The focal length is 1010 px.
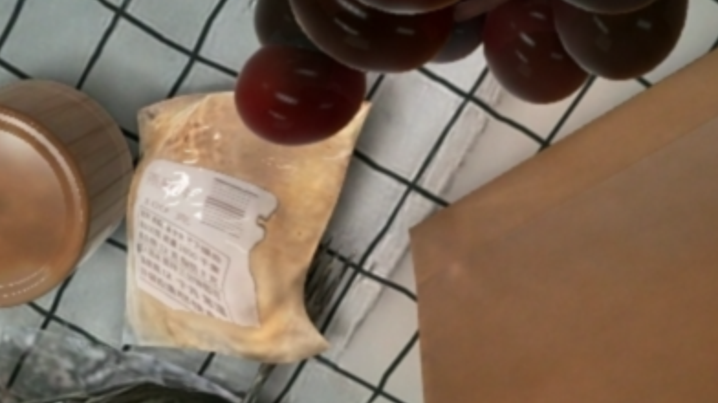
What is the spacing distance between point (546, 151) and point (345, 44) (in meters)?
0.32

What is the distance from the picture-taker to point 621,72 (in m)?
0.13

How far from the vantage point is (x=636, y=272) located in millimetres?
300

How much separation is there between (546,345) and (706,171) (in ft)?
0.28

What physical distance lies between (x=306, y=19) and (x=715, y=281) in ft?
0.54

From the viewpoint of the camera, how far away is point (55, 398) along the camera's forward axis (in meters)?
0.48

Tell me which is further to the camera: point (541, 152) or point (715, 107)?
point (541, 152)

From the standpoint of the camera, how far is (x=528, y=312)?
32.8cm

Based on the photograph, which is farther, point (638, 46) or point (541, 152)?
point (541, 152)

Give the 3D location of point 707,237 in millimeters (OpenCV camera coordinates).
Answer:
(100, 10, 288)

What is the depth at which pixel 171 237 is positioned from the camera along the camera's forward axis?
0.41 m

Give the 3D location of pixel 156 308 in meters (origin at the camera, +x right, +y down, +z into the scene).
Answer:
(-0.088, 0.047, 0.448)

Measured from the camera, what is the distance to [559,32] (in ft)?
0.43

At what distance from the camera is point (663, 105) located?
0.42 meters

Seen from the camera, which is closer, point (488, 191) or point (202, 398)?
point (488, 191)

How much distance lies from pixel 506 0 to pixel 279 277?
1.001ft

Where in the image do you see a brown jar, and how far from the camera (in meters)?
(17, 165), 0.400 meters

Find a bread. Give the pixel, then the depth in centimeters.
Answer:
(229, 244), 41.3 centimeters

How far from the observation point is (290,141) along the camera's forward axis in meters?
0.16
